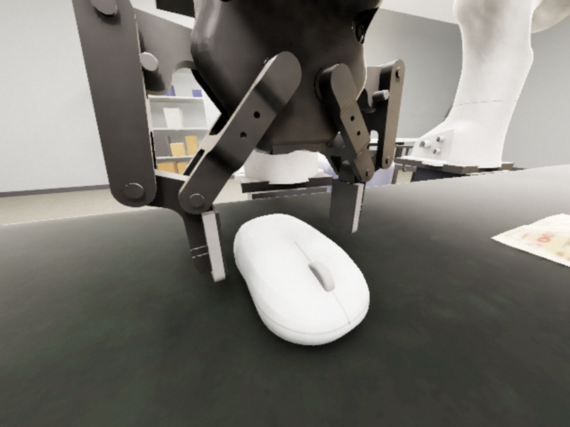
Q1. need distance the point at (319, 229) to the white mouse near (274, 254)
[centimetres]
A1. 9.6 cm.

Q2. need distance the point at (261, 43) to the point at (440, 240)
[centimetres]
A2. 19.8 cm.

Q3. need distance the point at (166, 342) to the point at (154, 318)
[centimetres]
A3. 1.9 cm.

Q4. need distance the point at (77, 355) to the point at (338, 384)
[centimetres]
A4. 11.4 cm.

